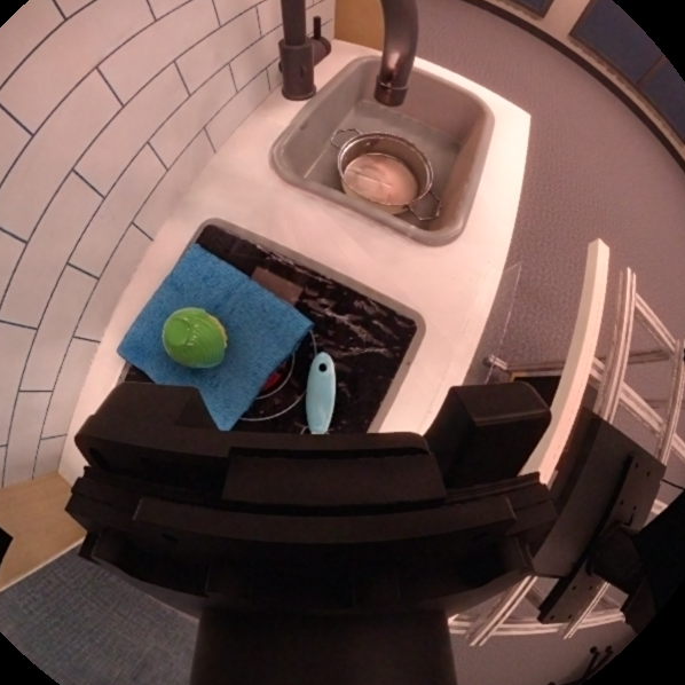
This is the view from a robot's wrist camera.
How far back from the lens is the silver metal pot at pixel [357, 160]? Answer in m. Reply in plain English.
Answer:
The estimated depth of the silver metal pot at pixel [357, 160] from the camera is 0.300 m.
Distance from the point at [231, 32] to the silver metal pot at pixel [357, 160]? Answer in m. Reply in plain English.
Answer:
The distance of the silver metal pot at pixel [357, 160] from the point at [231, 32] is about 0.198 m.
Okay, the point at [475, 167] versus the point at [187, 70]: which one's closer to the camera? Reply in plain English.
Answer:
Measured from the camera, the closer of the point at [475, 167] and the point at [187, 70] is the point at [187, 70].
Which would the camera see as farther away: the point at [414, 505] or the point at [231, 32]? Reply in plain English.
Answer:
In this photo, of the point at [414, 505] and the point at [231, 32], the more distant one is the point at [231, 32].
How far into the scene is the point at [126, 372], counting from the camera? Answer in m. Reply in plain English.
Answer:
From where the picture was taken, the point at [126, 372] is about 0.195 m away.
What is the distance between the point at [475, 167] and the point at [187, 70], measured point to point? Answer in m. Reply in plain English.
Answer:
The point at [475, 167] and the point at [187, 70] sit about 0.258 m from each other.
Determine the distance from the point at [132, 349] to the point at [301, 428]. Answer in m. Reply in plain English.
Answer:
Measured in 3D, the distance from the point at [132, 349] to the point at [301, 428] is 0.139 m.
